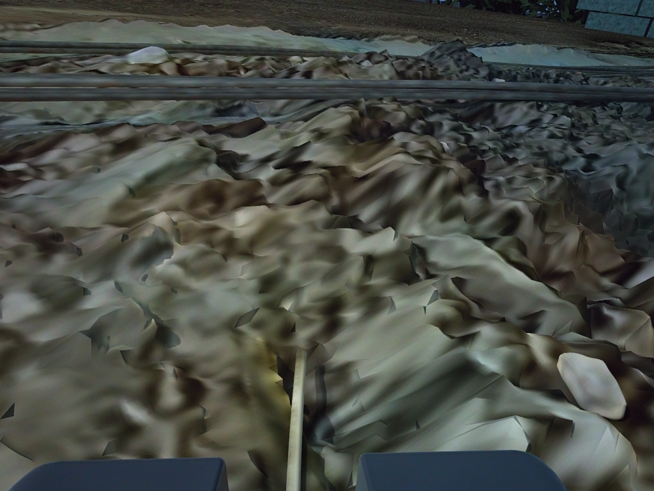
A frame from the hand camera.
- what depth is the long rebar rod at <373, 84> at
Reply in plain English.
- Somewhere near 47 cm.
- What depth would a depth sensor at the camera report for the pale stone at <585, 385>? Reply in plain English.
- Looks like 17 cm.
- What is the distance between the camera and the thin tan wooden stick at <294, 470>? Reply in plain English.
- 16 cm.
